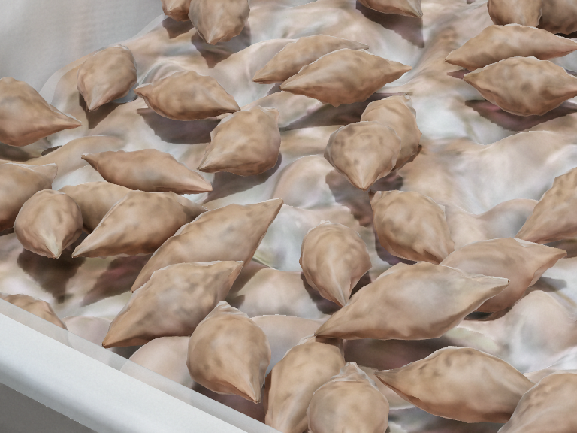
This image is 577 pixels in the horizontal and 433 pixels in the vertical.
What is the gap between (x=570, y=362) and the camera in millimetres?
666

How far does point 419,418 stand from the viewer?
644 millimetres

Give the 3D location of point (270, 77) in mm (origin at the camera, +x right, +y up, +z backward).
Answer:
(-7, 54, -821)

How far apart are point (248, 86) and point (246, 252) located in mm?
155

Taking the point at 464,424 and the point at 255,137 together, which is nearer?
the point at 464,424

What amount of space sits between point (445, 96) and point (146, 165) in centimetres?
13.8

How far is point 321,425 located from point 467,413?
0.142 ft

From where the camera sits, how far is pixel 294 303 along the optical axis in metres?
0.705

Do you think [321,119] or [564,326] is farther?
[321,119]

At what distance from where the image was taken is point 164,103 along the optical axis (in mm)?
791

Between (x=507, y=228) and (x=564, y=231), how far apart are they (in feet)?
0.093

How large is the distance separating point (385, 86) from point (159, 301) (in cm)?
18.9

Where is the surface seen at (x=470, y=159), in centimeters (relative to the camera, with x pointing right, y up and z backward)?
(6.7, 2.1, -77.5)

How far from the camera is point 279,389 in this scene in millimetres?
649

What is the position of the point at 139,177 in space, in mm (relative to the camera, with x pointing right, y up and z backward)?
(-52, 14, -740)

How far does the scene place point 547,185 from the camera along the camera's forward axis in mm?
765

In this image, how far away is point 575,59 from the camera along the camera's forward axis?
2.737 feet

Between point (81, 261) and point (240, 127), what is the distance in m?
0.079

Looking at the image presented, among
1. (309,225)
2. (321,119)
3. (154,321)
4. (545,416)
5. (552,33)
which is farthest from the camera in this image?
(552,33)

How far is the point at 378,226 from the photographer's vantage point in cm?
71.8

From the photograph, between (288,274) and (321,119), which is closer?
(288,274)

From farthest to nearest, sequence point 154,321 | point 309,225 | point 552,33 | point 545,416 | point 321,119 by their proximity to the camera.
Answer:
point 552,33
point 321,119
point 309,225
point 154,321
point 545,416

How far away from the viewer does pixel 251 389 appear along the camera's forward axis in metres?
0.633
